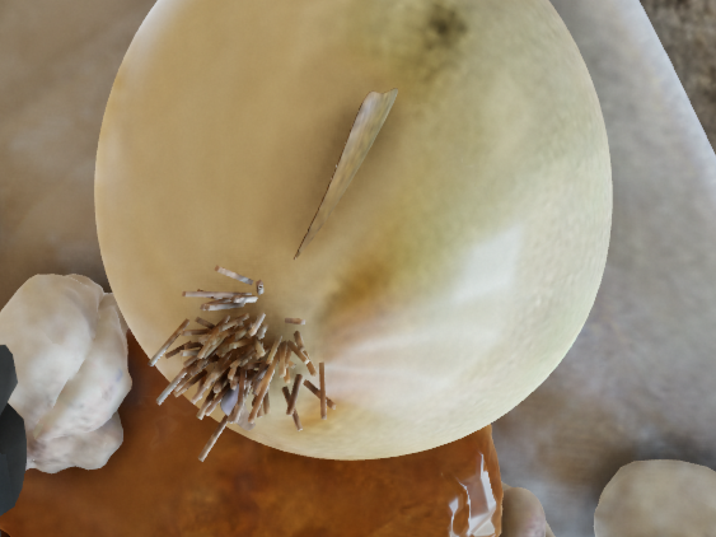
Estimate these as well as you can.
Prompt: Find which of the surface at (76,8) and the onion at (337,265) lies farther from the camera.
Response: The surface at (76,8), I'd say.

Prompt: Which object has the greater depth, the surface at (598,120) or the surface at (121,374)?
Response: Farther: the surface at (121,374)

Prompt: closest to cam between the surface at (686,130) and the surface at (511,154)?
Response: the surface at (511,154)

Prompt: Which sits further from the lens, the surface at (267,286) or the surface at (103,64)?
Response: The surface at (103,64) is the farther one.

